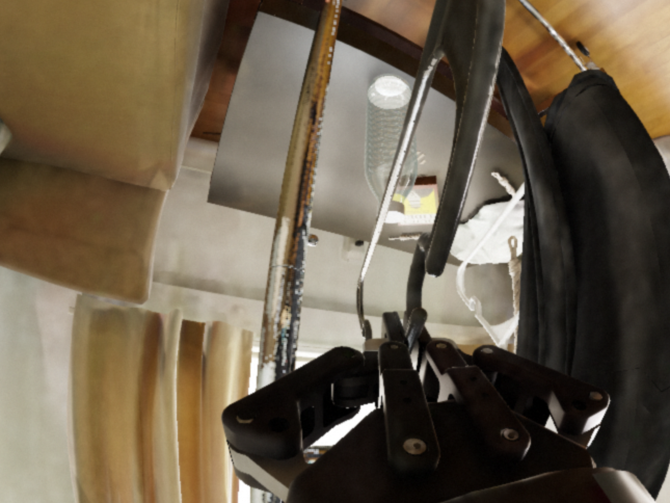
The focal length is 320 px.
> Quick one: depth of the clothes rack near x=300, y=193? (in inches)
8.3
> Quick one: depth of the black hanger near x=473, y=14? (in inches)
2.4
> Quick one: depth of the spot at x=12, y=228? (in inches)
20.4
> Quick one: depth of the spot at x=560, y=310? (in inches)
6.2
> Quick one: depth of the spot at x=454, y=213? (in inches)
3.5
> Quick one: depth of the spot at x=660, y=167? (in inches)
4.1
